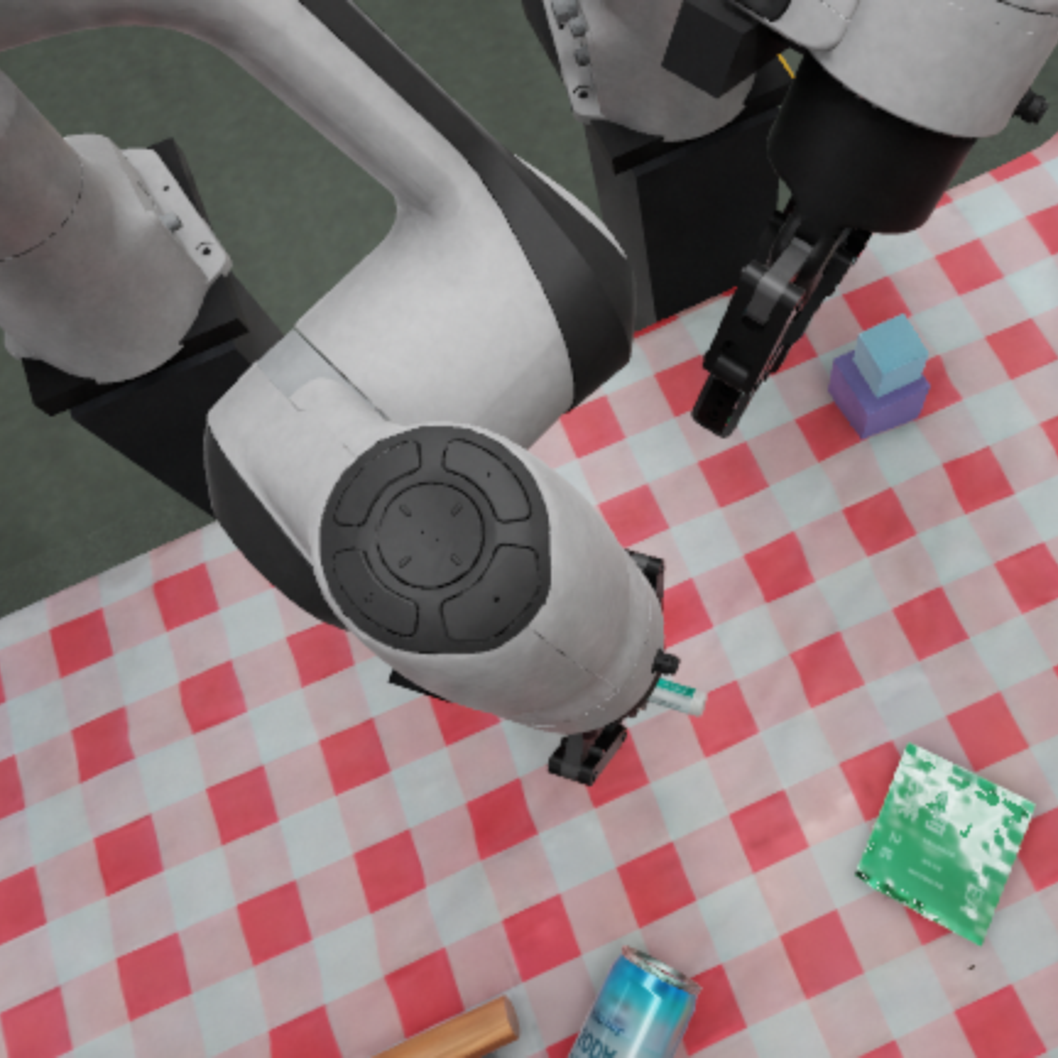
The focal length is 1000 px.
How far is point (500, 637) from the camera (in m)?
0.295
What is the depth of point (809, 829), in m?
0.659
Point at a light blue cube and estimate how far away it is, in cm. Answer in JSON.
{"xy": [900, 358], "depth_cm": 67.1}
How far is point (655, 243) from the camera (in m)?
0.941
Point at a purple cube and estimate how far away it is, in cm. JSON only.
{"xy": [890, 410], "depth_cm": 71.0}
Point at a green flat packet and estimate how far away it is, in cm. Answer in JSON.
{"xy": [978, 824], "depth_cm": 64.2}
